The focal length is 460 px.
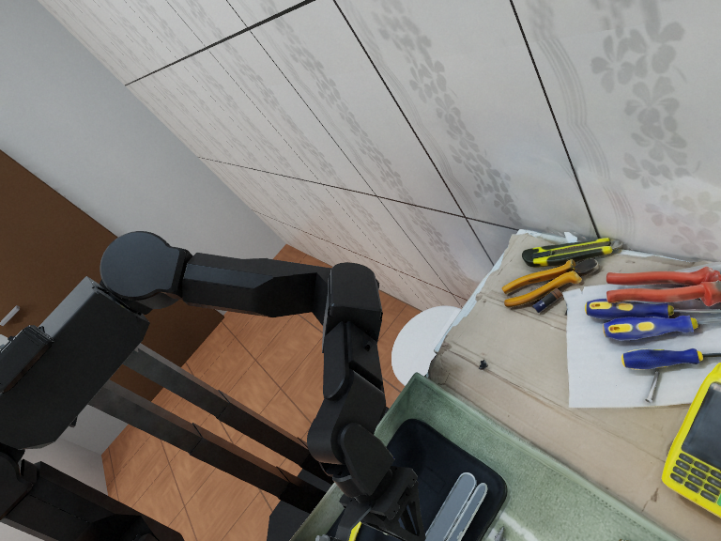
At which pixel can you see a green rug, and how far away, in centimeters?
(555,503), 60.3 centimeters

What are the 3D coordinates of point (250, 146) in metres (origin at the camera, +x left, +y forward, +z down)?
(0.445, 1.841, -0.502)

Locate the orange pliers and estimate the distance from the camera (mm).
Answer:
(698, 286), 620 mm

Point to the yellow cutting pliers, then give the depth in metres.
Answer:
[561, 276], 0.769 metres

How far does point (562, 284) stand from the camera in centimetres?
77.1

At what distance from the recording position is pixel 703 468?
500mm

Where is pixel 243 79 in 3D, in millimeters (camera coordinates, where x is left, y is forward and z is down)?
(333, 1301, -545)

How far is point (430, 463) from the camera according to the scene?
2.403 ft

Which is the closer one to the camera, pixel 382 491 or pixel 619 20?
pixel 619 20

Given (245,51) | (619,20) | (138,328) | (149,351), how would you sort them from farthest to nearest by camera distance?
(245,51), (149,351), (138,328), (619,20)

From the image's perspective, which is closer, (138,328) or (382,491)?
(382,491)

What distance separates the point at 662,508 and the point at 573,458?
11.0 cm

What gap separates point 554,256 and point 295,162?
1057 mm

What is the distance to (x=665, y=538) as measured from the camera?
51.9 centimetres

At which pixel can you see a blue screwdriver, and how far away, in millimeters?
(684,322), 613 millimeters

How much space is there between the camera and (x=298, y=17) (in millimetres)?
861

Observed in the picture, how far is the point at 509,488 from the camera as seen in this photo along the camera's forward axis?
2.125 feet

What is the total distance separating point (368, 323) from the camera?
0.71 m

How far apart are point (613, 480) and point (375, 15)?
0.74 m

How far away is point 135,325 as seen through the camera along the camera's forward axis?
778 mm

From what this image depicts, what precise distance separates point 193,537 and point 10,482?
1.70 m
